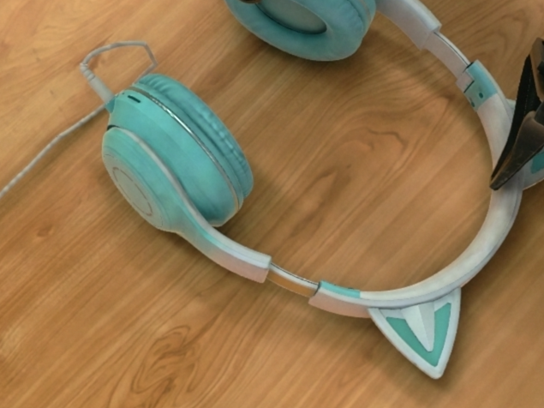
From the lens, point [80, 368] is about 73.7 centimeters away.
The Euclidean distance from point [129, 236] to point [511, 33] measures 26.3 centimeters.
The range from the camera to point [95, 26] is 81.9 centimeters.
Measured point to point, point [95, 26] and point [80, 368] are 21.2 centimeters apart.
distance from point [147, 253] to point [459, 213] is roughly 18.0 centimeters
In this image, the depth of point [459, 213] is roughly 77.6 centimeters.
